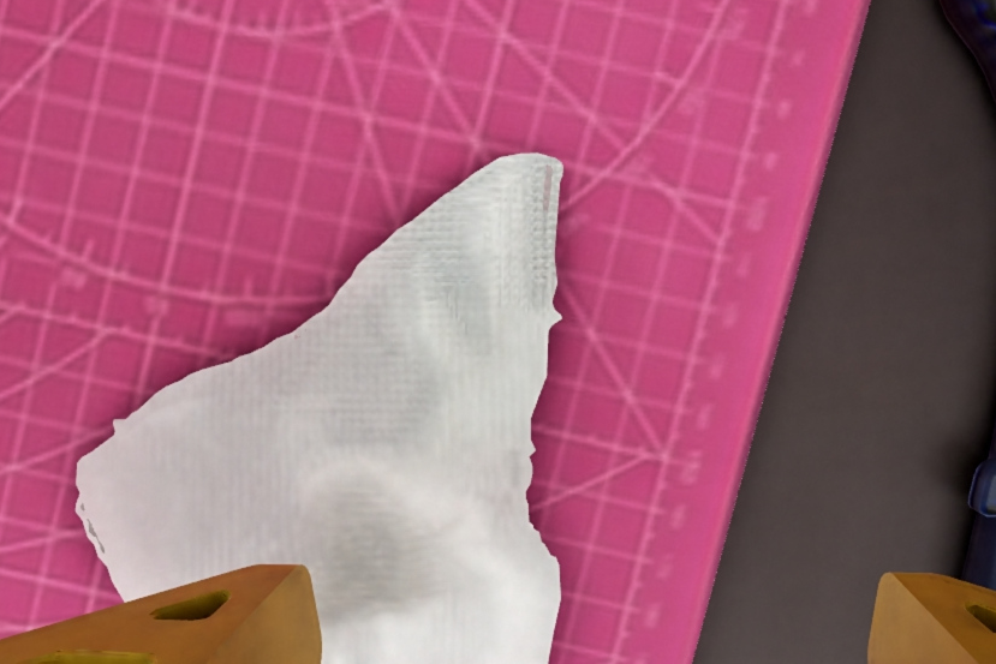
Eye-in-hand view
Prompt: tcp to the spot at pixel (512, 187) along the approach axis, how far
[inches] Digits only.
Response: 3.3

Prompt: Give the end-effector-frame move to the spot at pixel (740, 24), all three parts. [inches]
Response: right by 1.1; up by 1.6; forward by 4.2

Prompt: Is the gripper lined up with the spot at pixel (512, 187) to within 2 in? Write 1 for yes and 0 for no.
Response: 1

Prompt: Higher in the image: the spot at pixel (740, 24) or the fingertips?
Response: the spot at pixel (740, 24)

